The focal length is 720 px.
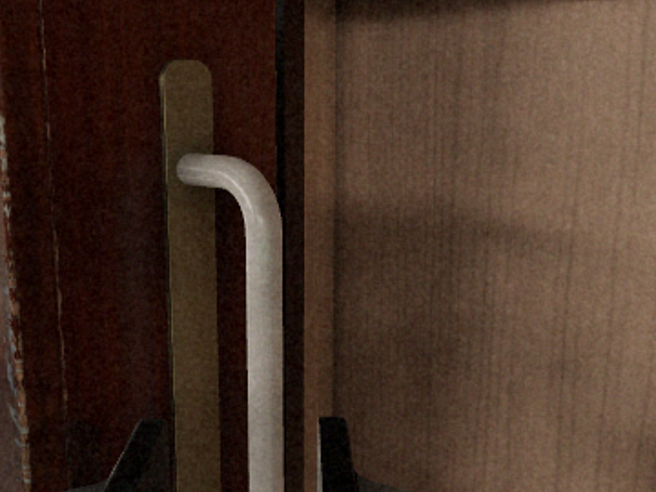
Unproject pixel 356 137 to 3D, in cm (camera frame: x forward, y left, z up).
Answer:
(34.0, -1.3, 5.1)

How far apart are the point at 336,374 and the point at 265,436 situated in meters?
0.172

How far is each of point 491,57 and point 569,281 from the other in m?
0.092

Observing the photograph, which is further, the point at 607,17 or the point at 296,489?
the point at 296,489

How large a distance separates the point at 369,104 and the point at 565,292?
0.123 metres

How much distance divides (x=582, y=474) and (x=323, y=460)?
0.592ft

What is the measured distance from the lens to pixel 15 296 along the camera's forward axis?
0.587ft

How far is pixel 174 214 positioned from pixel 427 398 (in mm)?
170

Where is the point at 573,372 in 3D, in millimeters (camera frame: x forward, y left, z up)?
(278, -94, -49)

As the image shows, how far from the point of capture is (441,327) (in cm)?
31.9

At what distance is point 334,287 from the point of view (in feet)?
1.189

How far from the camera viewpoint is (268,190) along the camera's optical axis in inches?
7.55

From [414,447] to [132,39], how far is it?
0.750ft

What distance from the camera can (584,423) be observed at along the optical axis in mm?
277

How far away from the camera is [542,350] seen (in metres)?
0.286

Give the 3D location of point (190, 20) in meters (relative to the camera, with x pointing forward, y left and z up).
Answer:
(0.206, 0.039, 0.064)

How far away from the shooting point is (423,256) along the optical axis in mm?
321

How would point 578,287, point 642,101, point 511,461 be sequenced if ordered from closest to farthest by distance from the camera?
point 642,101 < point 578,287 < point 511,461

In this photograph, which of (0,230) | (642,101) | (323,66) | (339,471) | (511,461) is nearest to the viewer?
(339,471)

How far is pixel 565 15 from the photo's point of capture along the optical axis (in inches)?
10.30

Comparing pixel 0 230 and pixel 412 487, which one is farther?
pixel 412 487

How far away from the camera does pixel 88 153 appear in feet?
0.620
